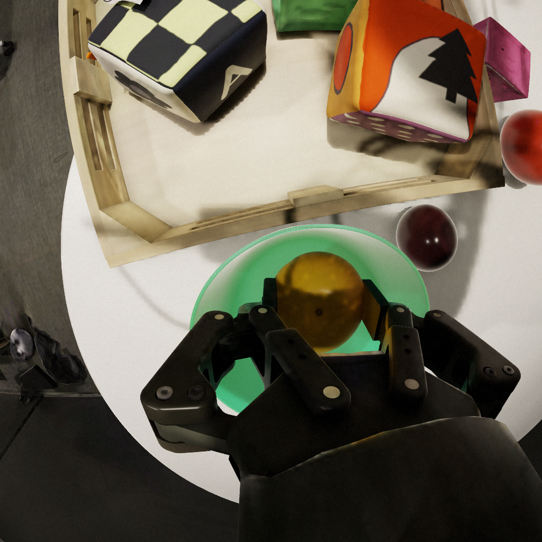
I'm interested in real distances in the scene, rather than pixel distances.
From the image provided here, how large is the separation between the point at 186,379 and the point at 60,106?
49.84 inches

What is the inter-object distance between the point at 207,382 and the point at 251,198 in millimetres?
154

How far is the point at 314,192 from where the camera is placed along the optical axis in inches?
6.53

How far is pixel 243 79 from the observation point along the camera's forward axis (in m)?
0.166

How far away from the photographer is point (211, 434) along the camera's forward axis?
0.071 meters

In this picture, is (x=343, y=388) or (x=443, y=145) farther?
(x=443, y=145)

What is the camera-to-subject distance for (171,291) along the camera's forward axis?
23.8 centimetres

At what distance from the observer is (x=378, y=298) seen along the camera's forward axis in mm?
140

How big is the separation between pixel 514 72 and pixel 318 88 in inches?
6.77

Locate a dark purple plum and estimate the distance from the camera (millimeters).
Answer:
[434, 240], 175 millimeters

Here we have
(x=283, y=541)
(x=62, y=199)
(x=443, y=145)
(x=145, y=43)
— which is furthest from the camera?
(x=62, y=199)

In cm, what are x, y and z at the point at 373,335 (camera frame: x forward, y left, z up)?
(13.9, -5.5, -3.4)

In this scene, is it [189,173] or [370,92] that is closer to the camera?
[370,92]

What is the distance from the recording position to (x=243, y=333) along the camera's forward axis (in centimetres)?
11.7

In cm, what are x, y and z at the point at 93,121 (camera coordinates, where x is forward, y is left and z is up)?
(15.5, 12.9, 10.9)

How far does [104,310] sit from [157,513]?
33.42 inches

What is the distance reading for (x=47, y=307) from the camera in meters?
1.080

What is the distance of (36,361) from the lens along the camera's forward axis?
47.98 inches
